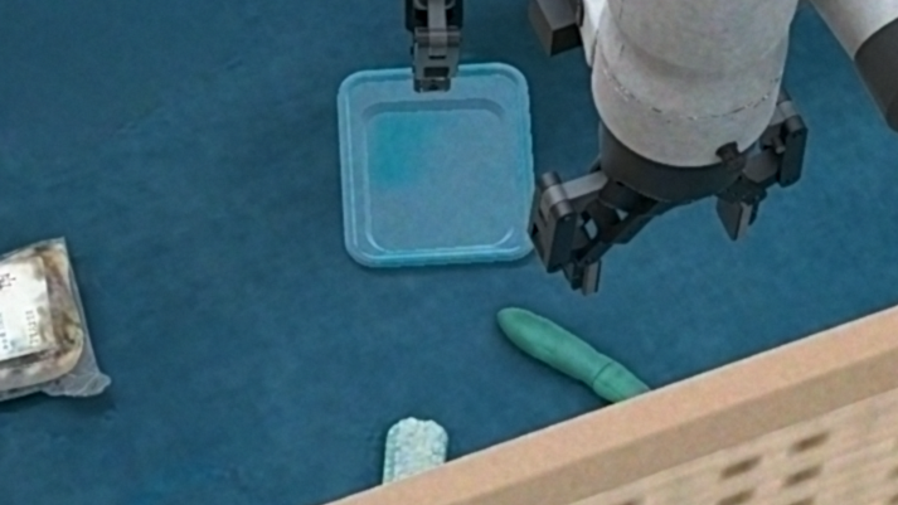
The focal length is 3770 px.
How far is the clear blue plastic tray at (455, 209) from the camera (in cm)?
227.0
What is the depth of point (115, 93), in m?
2.30
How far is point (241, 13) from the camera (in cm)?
233.7
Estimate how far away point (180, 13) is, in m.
2.33
